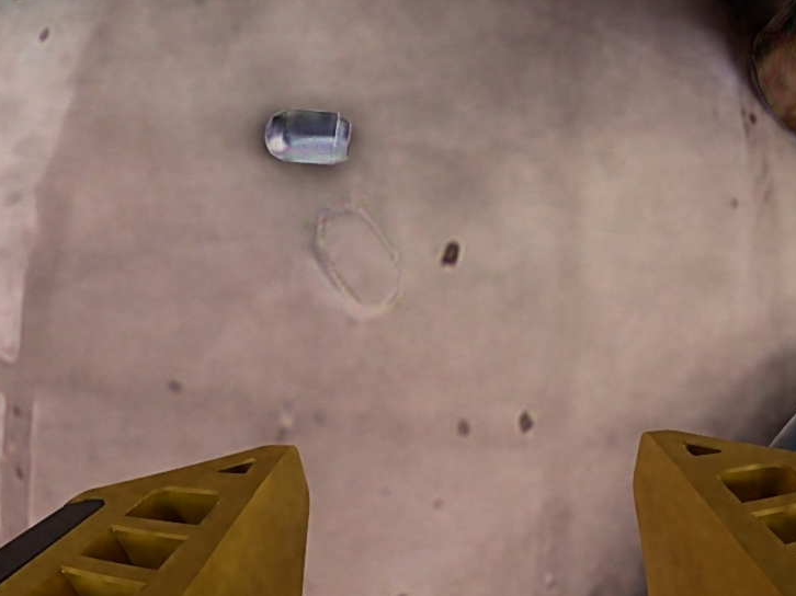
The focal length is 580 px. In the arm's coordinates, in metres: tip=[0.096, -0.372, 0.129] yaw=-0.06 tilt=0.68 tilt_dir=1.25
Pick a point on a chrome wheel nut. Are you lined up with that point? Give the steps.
Chrome wheel nut: pixel (287, 135)
Where the gripper would land if lowered vertically: (406, 423)
Gap right in the picture ≈ -0.041 m
Gap up in the picture ≈ 0.097 m
Picture right, in the arm's axes = (cos(yaw), sin(yaw)) = (cos(-0.06), sin(-0.06)) = (0.998, -0.060)
Picture up, in the arm's axes = (-sin(yaw), cos(yaw)) = (0.060, 0.998)
Move = gap right × picture right + gap up × picture up = -0.041 × (0.998, -0.060) + 0.097 × (0.060, 0.998) = (-0.035, 0.099) m
Target = tip + move = (0.096, -0.372) + (-0.035, 0.099) = (0.061, -0.273) m
Distance to move = √((-0.035)² + 0.099²) = 0.105 m
Lined up (within 0.02 m)? 0.105 ≥ 0.02, so no
